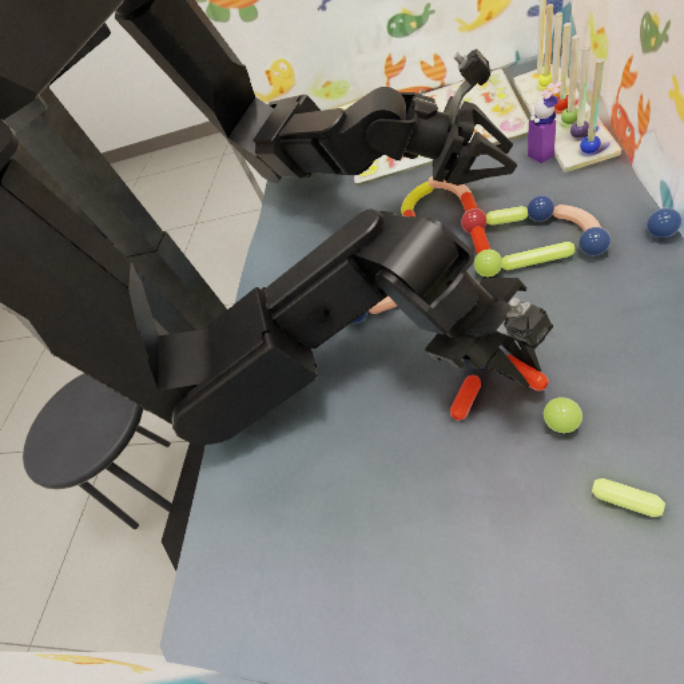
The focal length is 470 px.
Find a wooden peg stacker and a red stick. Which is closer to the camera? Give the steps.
Wooden peg stacker: pixel (524, 84), depth ≈ 84.2 cm
Red stick: pixel (468, 389), depth ≈ 51.6 cm
Depths: 51.6 < 84.2
Answer: red stick
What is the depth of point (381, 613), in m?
0.431
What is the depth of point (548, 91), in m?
0.652
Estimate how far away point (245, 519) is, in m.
0.529
